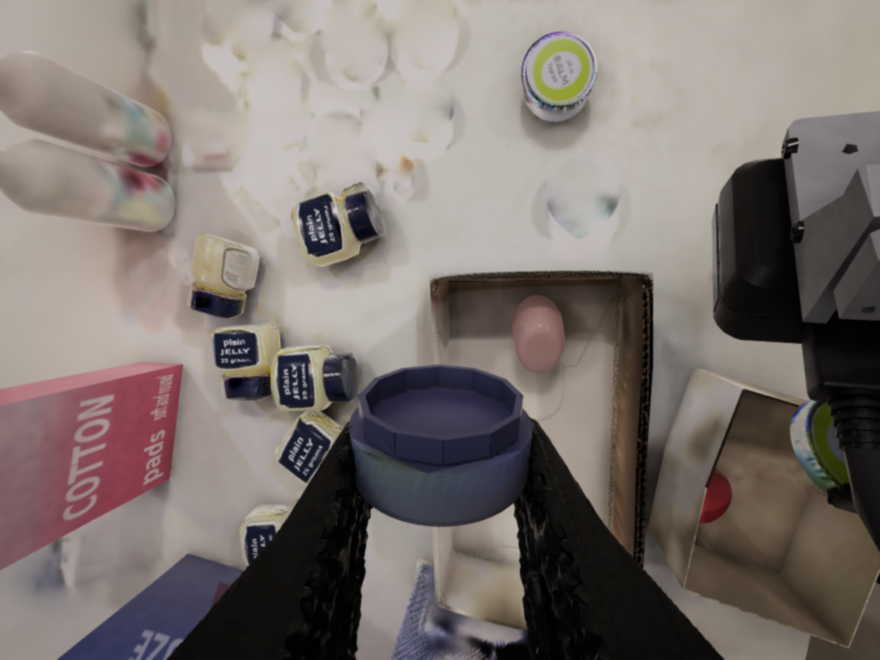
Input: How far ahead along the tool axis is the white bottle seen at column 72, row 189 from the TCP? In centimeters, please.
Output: 17.2cm
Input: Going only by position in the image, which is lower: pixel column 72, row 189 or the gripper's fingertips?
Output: the gripper's fingertips
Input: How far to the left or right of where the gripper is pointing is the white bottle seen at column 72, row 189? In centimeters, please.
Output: left: 20.1cm
